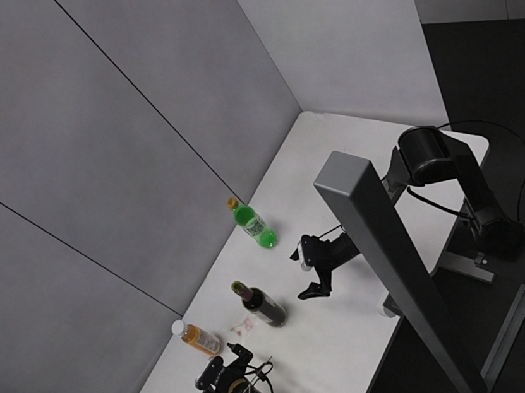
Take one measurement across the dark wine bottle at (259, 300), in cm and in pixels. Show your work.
True size ~ 6.1 cm
Edges: (251, 312), (265, 293)
Apparent size = sqrt((265 - 251)**2 + (312 - 293)**2) = 24 px
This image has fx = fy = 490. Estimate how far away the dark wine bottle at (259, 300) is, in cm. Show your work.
Depth = focal length * true size / apparent size = 490 * 6.1 / 24 = 124.5 cm
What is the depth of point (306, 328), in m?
1.281
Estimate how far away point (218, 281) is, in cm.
150.7
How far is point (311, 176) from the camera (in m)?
1.531
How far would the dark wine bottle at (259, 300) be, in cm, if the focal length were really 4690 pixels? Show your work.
Depth = focal length * true size / apparent size = 4690 * 6.1 / 24 = 1192.0 cm
